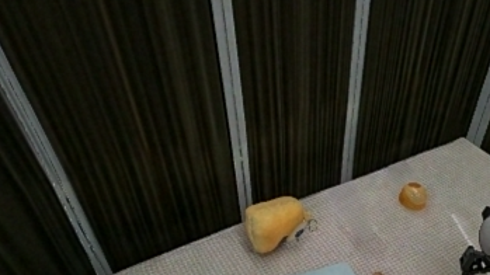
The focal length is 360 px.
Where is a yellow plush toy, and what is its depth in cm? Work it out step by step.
Location: (284, 211)
Edge pixels: (247, 233), (304, 210)
Apparent span = √((304 − 247)² + (233 − 210)²) = 61 px
True span ≈ 16.6 cm
Depth = focal length × true span ÷ apparent span = 360 × 16.6 ÷ 61 = 98.0 cm
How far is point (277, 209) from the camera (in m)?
0.936
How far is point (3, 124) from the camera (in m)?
0.749
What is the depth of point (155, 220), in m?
1.045
